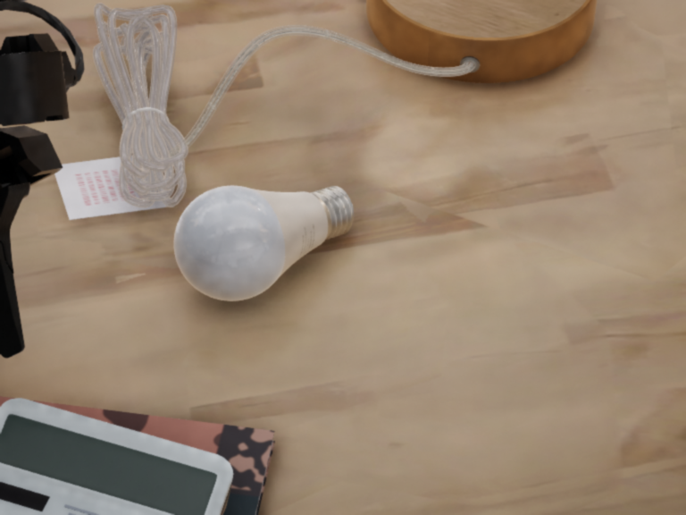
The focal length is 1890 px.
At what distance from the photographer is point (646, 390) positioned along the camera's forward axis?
945 mm

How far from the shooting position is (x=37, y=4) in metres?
1.158

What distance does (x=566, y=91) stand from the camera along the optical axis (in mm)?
1104

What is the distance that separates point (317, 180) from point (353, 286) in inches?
3.29

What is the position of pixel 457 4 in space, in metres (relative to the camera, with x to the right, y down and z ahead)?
(0.067, -0.148, 1.106)

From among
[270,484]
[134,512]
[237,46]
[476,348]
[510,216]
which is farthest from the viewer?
[237,46]

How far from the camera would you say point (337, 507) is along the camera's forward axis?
894mm

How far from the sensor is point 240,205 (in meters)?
0.951

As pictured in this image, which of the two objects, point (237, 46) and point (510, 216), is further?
point (237, 46)

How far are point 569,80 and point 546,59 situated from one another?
0.064 ft

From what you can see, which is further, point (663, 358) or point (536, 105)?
point (536, 105)

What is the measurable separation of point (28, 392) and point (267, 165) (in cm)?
20.2

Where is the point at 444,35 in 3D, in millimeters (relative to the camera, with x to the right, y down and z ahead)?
(58, -128, 1087)

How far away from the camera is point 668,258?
3.311 feet

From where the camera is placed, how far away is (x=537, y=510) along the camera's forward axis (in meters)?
0.893

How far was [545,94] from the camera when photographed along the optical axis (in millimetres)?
1102

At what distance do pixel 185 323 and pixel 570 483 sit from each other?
0.710 ft
